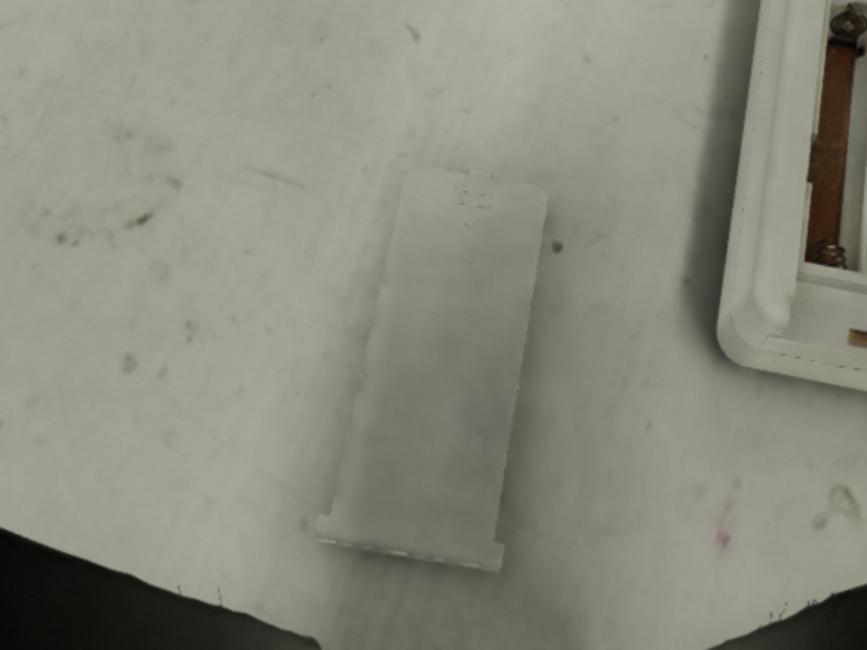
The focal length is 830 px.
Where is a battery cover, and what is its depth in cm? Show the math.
Position in the image: (405, 401)
Opposite edges: (406, 556), (470, 168)
Size in the image = √((470 - 406)² + (556 - 168)²) = 393 px
Real size ≈ 6.2 cm
Depth = focal length · real size / size in the image = 830 · 6.2 / 393 = 13.1 cm
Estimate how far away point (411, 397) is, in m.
0.125
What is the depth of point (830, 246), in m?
0.119
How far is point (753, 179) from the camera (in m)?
0.123
